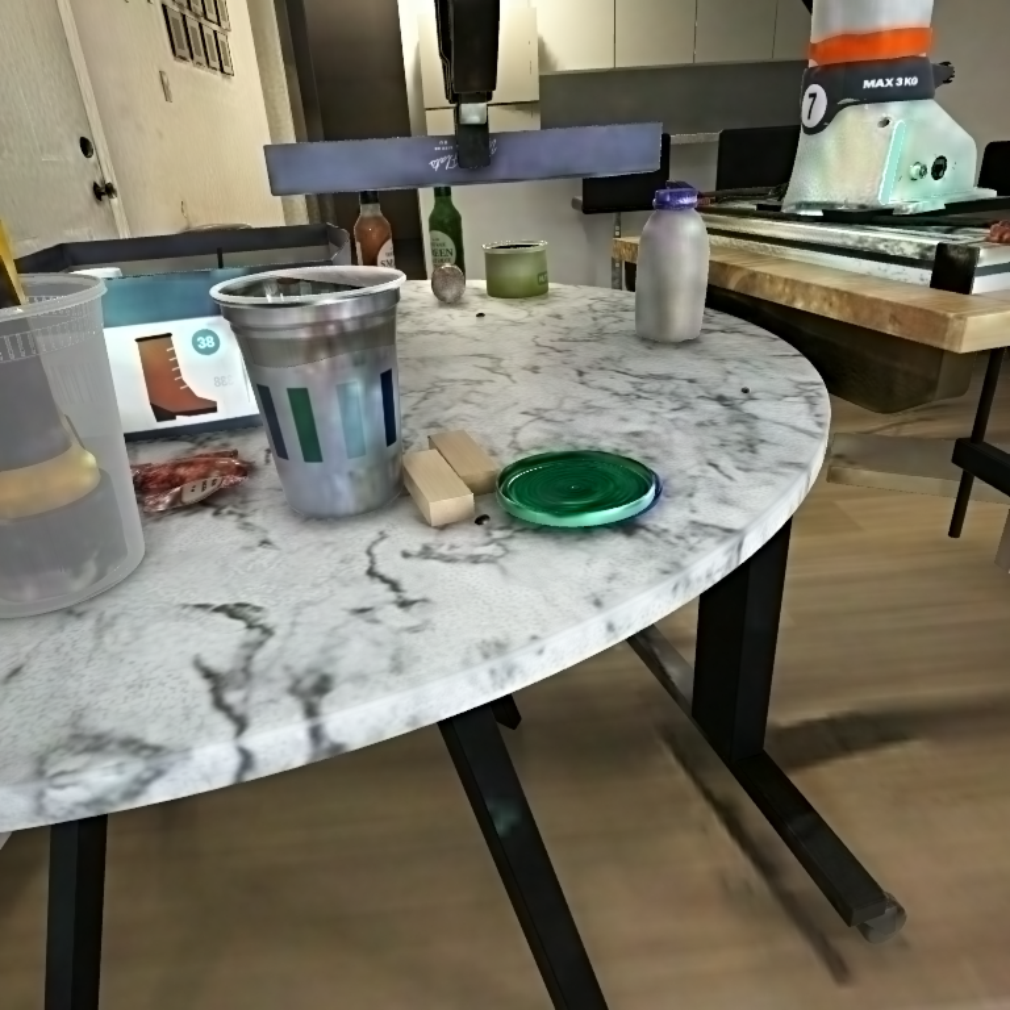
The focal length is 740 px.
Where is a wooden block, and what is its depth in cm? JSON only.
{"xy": [437, 500], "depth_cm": 39.8}
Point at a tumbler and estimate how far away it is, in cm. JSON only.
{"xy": [320, 416], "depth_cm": 38.3}
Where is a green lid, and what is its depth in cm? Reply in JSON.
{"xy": [600, 499], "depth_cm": 40.1}
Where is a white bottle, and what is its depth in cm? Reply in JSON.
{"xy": [676, 259], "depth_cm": 68.7}
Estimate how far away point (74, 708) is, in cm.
28.4
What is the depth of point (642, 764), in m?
1.22
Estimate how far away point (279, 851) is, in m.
1.11
